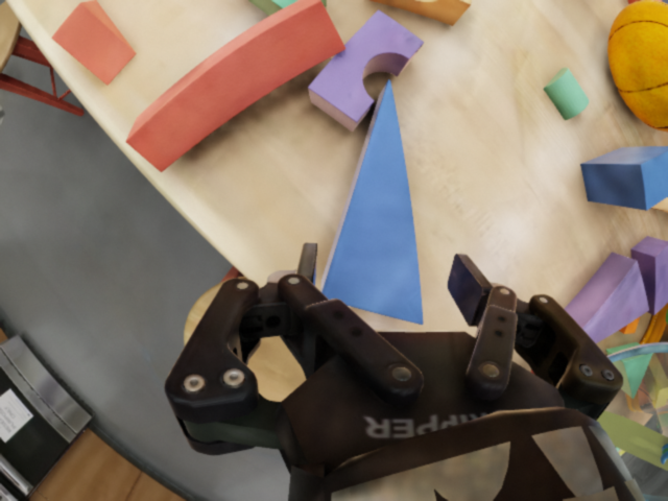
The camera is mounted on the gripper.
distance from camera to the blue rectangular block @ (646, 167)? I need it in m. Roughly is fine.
0.15

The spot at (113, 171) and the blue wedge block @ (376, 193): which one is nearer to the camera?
blue wedge block @ (376, 193)

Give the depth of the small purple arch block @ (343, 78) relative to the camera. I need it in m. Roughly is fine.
0.17

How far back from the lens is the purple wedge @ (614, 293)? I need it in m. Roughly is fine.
0.21

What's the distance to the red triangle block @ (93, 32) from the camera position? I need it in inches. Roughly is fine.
6

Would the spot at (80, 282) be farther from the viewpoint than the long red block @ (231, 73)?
yes

